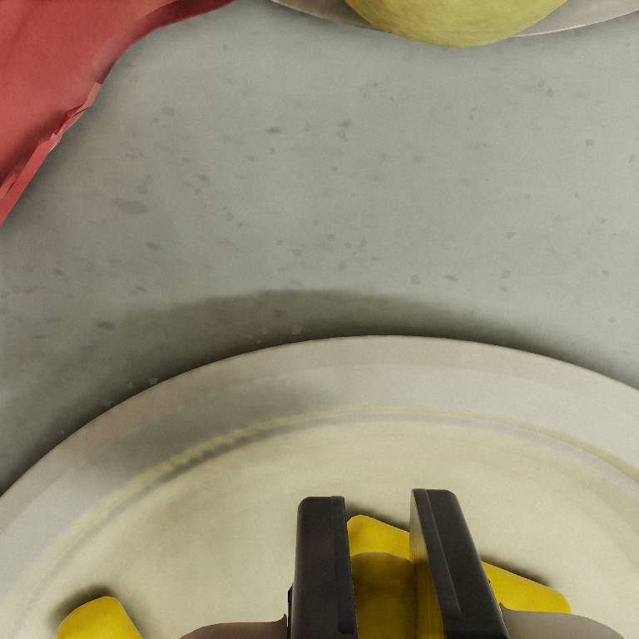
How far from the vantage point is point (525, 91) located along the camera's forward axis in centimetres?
13.0

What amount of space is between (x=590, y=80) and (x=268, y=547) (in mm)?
102

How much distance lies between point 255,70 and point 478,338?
0.202 feet

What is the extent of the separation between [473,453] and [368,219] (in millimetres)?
47

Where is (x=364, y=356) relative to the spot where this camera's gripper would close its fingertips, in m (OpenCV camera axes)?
(0.000, -0.028, 0.016)

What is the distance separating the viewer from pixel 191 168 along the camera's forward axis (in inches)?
5.24

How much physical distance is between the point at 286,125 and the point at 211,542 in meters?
0.078

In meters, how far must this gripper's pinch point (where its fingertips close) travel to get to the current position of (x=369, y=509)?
0.036

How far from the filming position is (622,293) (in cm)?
13.7

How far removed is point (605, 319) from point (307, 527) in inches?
2.90

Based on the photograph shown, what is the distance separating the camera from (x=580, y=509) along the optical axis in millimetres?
142

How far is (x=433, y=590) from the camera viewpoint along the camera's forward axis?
80 millimetres

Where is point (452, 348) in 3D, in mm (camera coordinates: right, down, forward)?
(21, 5, 123)

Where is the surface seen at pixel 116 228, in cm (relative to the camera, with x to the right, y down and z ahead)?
(-3.6, -1.6, 13.5)

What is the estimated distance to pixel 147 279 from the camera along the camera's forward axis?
0.137 m

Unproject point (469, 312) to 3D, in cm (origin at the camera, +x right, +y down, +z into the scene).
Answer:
(2.7, -0.1, 13.8)

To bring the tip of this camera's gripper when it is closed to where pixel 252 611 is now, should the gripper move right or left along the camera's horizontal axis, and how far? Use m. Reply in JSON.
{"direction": "left", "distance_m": 0.021}

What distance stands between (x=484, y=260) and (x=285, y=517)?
0.198 feet

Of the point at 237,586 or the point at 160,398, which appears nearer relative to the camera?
the point at 160,398

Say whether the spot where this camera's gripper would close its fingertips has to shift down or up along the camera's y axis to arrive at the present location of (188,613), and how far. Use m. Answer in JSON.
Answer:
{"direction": "down", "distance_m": 0.023}

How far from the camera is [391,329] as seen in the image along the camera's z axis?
0.139 m

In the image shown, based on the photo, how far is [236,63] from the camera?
0.424 feet

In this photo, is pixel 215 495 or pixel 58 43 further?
pixel 215 495

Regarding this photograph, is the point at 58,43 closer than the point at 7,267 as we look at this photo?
Yes

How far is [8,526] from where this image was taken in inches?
5.08
